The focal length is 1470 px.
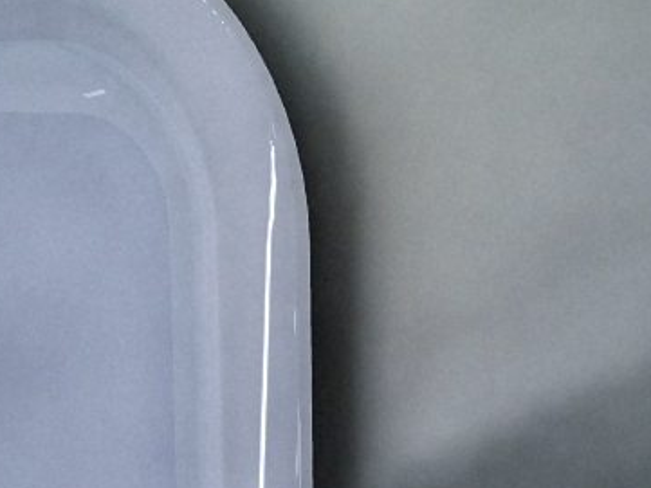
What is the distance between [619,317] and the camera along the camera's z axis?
126mm

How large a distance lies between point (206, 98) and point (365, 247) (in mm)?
21

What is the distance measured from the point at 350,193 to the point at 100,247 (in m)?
0.029

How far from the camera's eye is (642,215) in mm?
124

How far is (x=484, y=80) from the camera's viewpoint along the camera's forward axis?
130mm

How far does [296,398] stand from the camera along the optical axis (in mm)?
130

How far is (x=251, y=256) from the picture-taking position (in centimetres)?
12.9

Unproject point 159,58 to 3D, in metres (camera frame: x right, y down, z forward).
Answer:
(-0.015, -0.017, 0.132)

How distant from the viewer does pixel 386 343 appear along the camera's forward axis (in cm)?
13.8

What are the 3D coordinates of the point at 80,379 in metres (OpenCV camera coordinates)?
(-0.026, 0.014, 0.154)

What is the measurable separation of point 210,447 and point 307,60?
3.8cm

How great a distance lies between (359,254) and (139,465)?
0.034 meters

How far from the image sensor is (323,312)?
0.463 feet

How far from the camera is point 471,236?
132 mm

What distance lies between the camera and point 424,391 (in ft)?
0.448

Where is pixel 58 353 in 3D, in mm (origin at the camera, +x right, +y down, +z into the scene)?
(-28, 12, 155)

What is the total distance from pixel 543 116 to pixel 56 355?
2.35 inches
